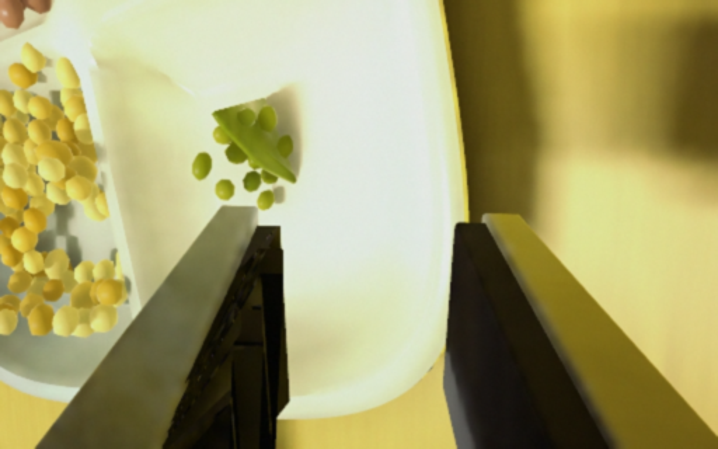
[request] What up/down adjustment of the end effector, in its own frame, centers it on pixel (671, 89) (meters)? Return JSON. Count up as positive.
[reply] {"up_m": 0.017}
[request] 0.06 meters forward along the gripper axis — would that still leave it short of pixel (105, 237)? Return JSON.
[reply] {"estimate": true}
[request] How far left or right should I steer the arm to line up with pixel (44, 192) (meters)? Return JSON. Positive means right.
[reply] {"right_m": -0.078}
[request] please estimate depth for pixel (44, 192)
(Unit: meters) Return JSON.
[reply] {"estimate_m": 0.204}
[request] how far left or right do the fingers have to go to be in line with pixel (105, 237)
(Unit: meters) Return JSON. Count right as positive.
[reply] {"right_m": -0.061}
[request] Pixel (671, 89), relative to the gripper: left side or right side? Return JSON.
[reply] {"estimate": "right"}
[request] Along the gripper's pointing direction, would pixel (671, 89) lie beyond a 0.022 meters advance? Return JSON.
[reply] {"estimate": true}
